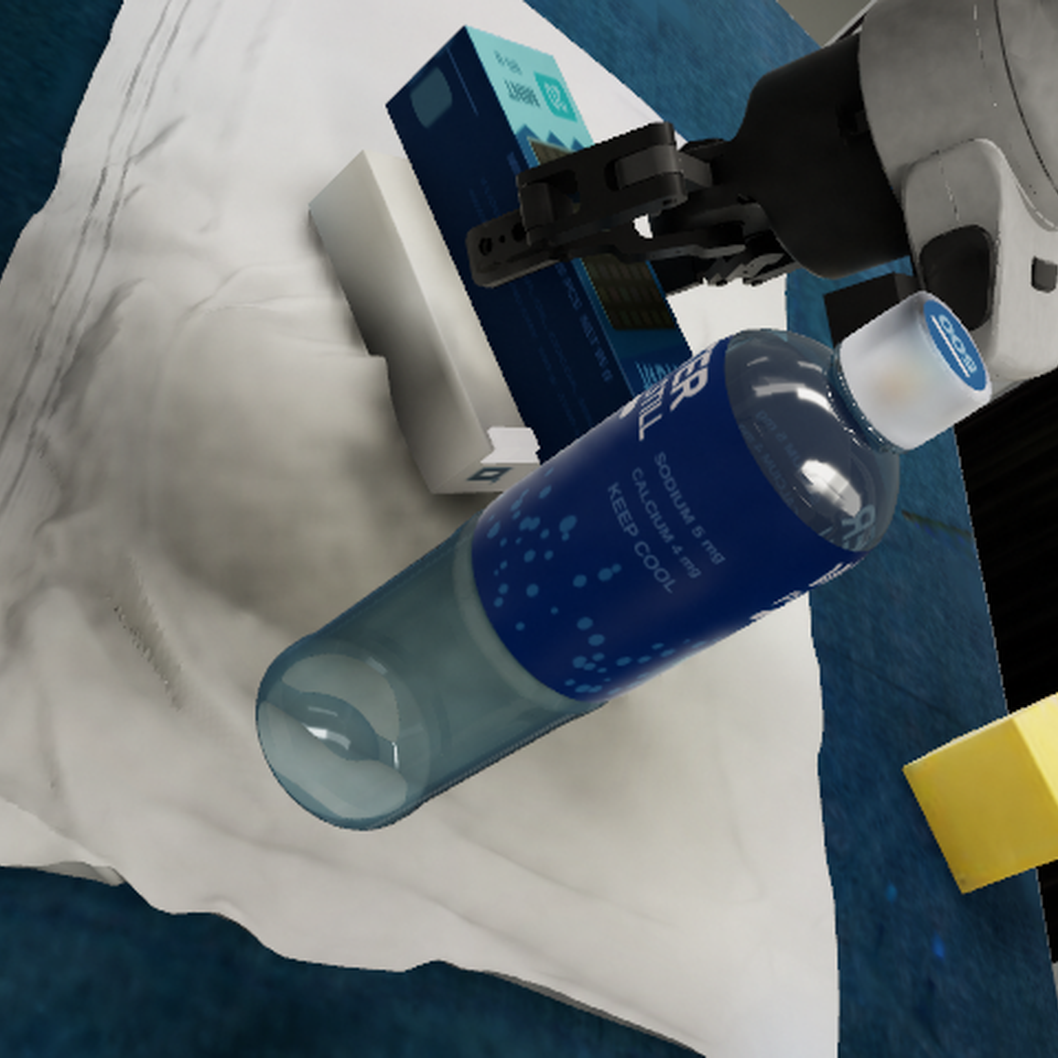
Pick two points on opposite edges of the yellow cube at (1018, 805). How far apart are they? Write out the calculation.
Actual span ~ 7.2 cm
Endpoints: (980, 727), (1046, 863)
Span in the image = sqrt((1046 - 980)**2 + (863 - 727)**2) = 151 px
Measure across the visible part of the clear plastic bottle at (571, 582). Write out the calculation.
Actual span ~ 6.3 cm
Endpoints: (511, 486), (638, 687)
Span in the image = sqrt((638 - 511)**2 + (687 - 486)**2) = 238 px
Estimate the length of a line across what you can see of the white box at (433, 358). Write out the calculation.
Actual span ~ 13.9 cm
Endpoints: (346, 167), (494, 491)
Span in the image = sqrt((494 - 346)**2 + (491 - 167)**2) = 356 px
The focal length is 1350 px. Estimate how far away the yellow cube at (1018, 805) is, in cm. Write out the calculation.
Distance from the camera = focal length * actual span / span in the image = 1350 * 7.2 / 151 = 64.4 cm
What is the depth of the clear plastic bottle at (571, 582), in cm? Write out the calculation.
Distance from the camera = focal length * actual span / span in the image = 1350 * 6.3 / 238 = 35.7 cm
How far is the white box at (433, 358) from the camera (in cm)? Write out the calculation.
Distance from the camera = focal length * actual span / span in the image = 1350 * 13.9 / 356 = 52.7 cm
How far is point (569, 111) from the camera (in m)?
0.551
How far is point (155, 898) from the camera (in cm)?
36.3
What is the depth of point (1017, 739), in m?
0.663
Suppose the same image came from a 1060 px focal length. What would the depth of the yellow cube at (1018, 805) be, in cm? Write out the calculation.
Distance from the camera = focal length * actual span / span in the image = 1060 * 7.2 / 151 = 50.5 cm
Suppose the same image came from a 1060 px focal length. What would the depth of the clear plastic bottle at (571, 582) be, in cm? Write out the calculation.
Distance from the camera = focal length * actual span / span in the image = 1060 * 6.3 / 238 = 28.1 cm
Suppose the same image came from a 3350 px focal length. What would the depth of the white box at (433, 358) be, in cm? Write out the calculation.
Distance from the camera = focal length * actual span / span in the image = 3350 * 13.9 / 356 = 130.8 cm
